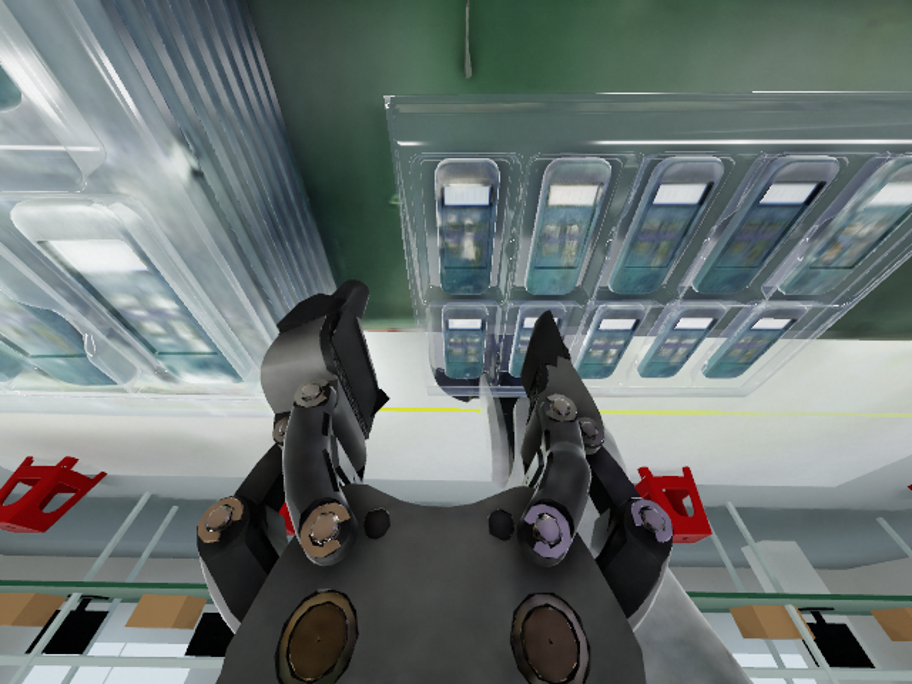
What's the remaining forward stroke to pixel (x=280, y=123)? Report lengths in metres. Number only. 0.180
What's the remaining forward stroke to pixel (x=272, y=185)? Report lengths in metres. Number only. 0.129
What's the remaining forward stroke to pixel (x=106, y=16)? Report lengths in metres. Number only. 0.063
